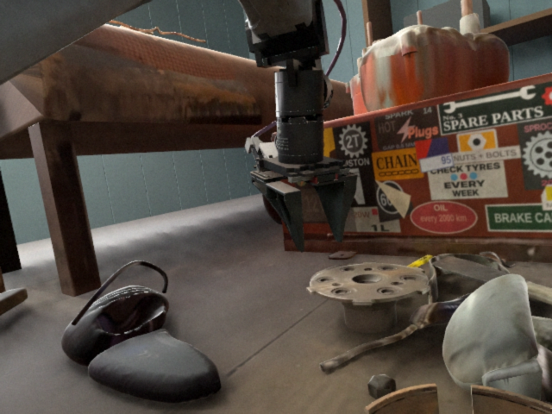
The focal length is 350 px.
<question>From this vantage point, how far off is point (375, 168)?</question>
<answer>About 52.9 cm</answer>
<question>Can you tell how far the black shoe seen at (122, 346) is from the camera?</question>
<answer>About 31.0 cm</answer>
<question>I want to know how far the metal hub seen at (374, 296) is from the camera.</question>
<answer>About 28.2 cm</answer>
